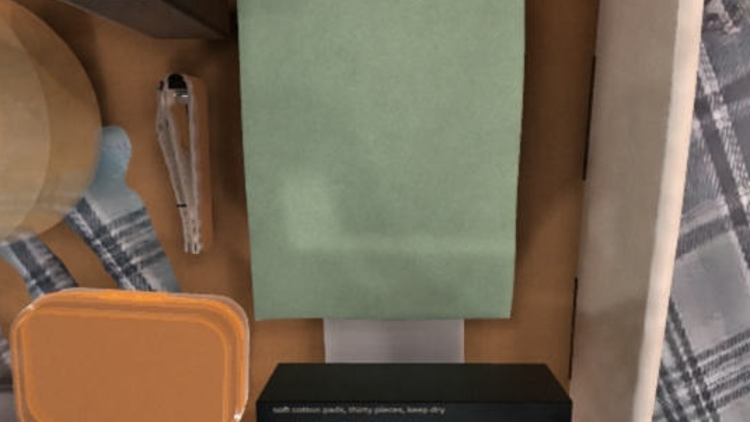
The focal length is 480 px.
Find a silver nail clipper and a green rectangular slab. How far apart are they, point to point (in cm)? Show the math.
Silver nail clipper: at (196, 211), depth ~ 13.9 cm
Green rectangular slab: at (432, 131), depth ~ 12.4 cm
Offset in the image plane ~ 7.0 cm
Depth offset = 13.9 - 12.4 = 1.5 cm
Total distance = sqrt(offset in the image plane**2 + depth offset**2) = sqrt(7.0**2 + 1.5**2) = 7.2 cm
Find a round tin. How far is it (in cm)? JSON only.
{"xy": [66, 112], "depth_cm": 12.6}
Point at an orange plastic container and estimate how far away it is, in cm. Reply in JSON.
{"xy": [157, 370], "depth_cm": 13.7}
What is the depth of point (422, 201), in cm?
12.7
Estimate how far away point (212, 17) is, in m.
0.126
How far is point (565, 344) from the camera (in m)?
0.161
